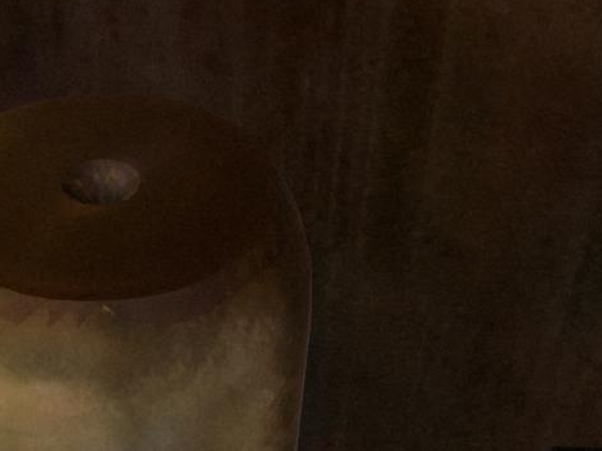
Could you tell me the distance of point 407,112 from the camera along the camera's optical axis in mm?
1083

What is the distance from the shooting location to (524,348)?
1.156 metres

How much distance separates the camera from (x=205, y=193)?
0.284ft

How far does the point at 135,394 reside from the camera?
0.256ft

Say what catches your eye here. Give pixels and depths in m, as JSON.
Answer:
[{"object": "foosball rod", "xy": [44, 289], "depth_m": 0.077}]

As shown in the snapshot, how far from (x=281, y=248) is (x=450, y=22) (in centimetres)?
95.4

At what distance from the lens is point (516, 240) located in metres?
1.093

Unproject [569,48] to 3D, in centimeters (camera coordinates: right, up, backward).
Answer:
(22.1, 14.7, -96.7)

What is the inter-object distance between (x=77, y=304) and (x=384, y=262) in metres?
1.124

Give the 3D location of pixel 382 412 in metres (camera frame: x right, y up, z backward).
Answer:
(0.094, -0.221, -1.317)

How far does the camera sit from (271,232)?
8.4cm

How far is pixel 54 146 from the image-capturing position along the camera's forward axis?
91 mm

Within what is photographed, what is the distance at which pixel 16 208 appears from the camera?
8.4cm
